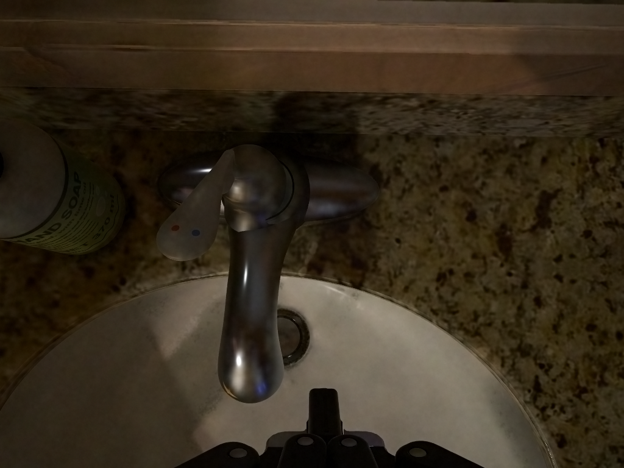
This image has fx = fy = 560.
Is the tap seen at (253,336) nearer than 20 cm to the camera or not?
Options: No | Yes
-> No
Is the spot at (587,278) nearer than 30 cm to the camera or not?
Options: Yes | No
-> No
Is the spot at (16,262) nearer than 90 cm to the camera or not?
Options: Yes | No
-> Yes
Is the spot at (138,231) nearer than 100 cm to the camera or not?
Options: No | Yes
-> Yes
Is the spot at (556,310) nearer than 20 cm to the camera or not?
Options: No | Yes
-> No
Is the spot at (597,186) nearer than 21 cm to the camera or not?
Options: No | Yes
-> No
